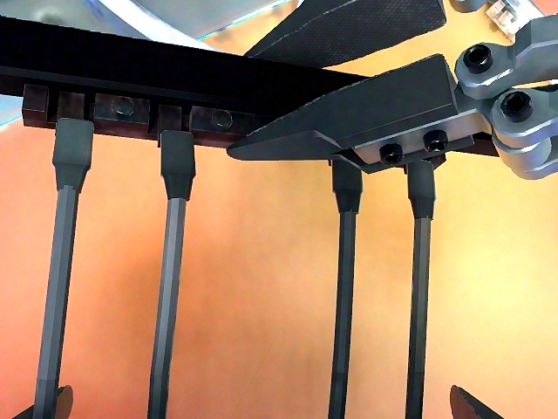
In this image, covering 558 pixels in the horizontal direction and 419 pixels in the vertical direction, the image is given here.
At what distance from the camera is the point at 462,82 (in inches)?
4.32

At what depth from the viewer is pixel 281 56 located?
14.9cm

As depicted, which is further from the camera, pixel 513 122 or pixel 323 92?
pixel 323 92

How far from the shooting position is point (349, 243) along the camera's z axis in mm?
141

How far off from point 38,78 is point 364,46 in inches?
3.17

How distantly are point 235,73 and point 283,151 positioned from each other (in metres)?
0.024

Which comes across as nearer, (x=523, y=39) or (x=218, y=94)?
(x=523, y=39)

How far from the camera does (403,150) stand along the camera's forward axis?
127mm

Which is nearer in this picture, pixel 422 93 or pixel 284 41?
pixel 422 93

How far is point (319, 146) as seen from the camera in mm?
136

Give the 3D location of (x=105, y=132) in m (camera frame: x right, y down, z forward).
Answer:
(-0.042, -0.019, 0.136)

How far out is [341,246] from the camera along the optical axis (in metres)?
0.142

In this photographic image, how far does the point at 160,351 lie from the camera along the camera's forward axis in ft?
0.412

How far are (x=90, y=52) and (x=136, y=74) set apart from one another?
0.038 ft

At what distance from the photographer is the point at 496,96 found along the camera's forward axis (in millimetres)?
112

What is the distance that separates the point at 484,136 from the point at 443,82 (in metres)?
0.058

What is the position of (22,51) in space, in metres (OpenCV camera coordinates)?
(-0.058, -0.036, 0.127)
